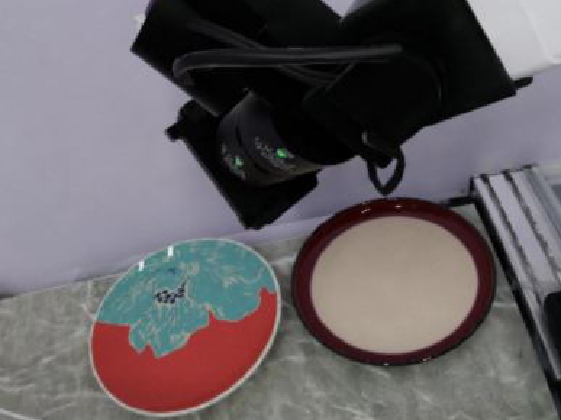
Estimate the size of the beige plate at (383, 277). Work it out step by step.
True size ≈ 20.9 cm
Opposite edges: (289, 281), (497, 281)
Size in pixels = 497 - 289 = 208 px
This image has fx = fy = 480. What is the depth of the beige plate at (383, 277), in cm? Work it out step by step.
Distance from the camera = focal length × true size / size in pixels = 480 × 20.9 / 208 = 48.2 cm
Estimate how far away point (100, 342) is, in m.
0.460
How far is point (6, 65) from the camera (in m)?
0.366
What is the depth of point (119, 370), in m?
0.444
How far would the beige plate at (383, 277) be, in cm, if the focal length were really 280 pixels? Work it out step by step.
Distance from the camera = focal length × true size / size in pixels = 280 × 20.9 / 208 = 28.1 cm
